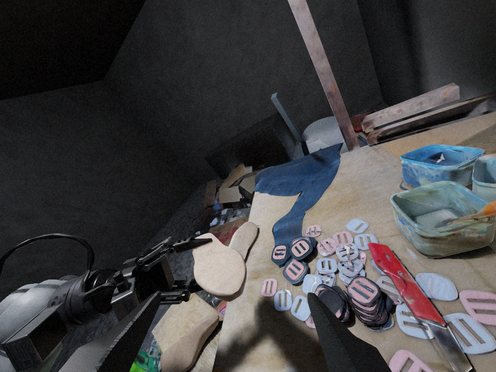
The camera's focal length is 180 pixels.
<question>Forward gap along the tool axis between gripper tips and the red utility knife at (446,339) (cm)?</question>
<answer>9.3 cm</answer>
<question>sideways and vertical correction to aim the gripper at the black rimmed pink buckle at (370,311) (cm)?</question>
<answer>right by 20.0 cm / down by 16.8 cm</answer>
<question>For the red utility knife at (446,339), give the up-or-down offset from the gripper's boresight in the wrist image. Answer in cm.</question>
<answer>down by 16.1 cm</answer>
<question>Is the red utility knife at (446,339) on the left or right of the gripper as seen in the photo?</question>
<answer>right</answer>
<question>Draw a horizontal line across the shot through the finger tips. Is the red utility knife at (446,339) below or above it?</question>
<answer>below</answer>
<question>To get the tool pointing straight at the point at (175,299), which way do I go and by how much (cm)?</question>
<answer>left by 11.5 cm / down by 16.7 cm</answer>
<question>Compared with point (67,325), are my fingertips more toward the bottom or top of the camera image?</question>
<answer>top</answer>
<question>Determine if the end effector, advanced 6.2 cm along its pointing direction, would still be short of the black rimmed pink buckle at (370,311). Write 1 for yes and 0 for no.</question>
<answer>1</answer>
